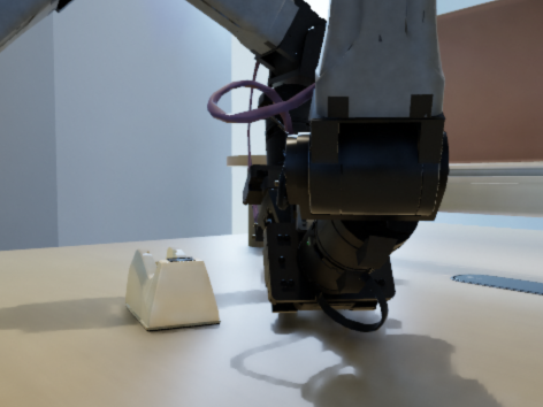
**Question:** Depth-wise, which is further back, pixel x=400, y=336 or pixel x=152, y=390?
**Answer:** pixel x=400, y=336

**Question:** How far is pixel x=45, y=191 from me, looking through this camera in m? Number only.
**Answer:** 2.062

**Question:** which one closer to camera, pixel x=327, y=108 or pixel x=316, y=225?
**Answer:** pixel x=327, y=108

